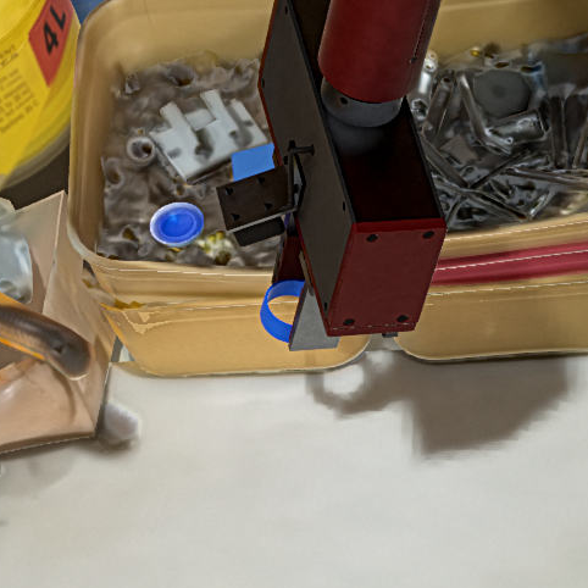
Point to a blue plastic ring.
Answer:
[282,328]

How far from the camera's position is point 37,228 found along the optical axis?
1.40 metres

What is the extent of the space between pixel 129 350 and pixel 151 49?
0.621 feet

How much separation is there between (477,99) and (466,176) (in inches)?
2.27

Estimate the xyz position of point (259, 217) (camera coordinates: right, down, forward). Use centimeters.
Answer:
(-1.6, -3.6, 117.7)

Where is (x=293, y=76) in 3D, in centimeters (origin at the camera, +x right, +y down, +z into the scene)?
(0.0, -10.1, 117.3)

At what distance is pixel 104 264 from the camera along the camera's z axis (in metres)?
1.32

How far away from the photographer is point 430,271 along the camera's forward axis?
1.12m

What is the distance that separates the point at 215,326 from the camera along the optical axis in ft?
4.49

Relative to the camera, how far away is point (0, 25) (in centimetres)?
139.0

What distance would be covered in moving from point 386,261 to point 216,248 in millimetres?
276

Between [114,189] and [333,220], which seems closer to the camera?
[333,220]

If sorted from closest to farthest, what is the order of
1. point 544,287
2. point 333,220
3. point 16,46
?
1. point 333,220
2. point 544,287
3. point 16,46

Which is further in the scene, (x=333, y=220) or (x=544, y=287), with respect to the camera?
(x=544, y=287)

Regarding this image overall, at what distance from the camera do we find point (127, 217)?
4.591 feet

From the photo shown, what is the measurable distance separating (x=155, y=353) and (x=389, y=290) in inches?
11.39

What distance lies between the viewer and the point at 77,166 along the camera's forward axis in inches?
53.96

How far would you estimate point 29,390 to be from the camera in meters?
1.34
